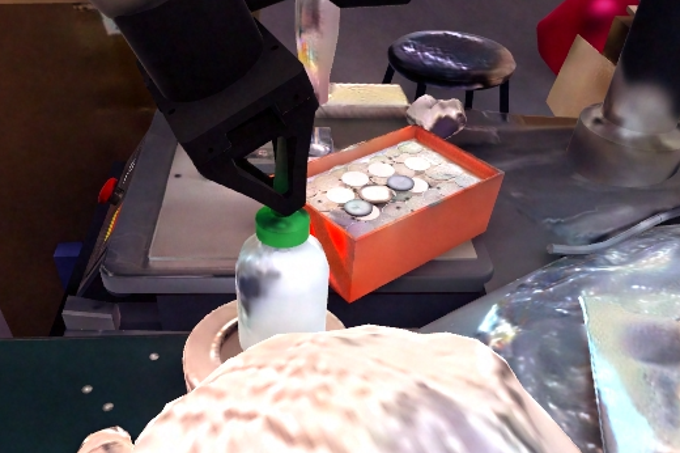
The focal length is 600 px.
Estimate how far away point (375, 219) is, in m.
0.531
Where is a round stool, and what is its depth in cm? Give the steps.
Position in the image: (430, 67)
Edges: (387, 59), (511, 76)
Size in pixels = √((511 - 387)² + (76 - 59)²) = 125 px
Actual size ≈ 28.0 cm
Depth = focal length × actual size / size in pixels = 600 × 28.0 / 125 = 134.4 cm
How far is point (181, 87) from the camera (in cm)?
27.6
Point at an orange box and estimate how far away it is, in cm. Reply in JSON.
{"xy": [436, 228], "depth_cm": 55.5}
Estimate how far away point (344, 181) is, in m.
0.573
